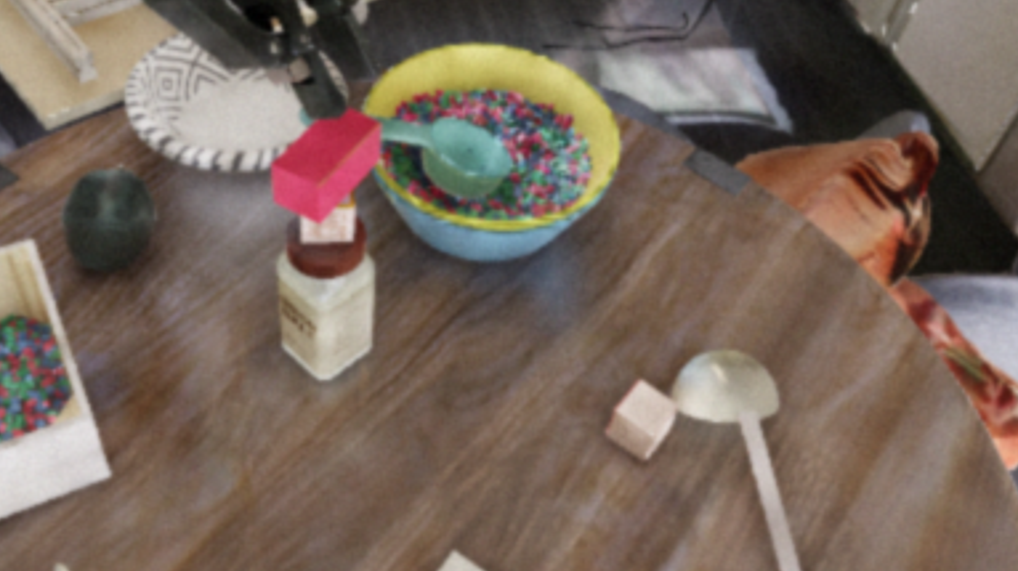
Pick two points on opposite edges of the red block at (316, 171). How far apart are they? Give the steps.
Real span ≈ 6.7 cm
Endpoints: (282, 206), (371, 117)
Span in the image = √((371 − 282)² + (206 − 117)²) = 126 px
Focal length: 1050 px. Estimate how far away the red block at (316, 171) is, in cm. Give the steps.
Depth = focal length × real span / span in the image = 1050 × 6.7 / 126 = 55.8 cm
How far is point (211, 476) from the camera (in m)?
0.590
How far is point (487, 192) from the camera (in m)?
0.709
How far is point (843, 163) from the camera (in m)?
1.161
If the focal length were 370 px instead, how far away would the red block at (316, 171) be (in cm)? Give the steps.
Depth = focal length × real span / span in the image = 370 × 6.7 / 126 = 19.7 cm
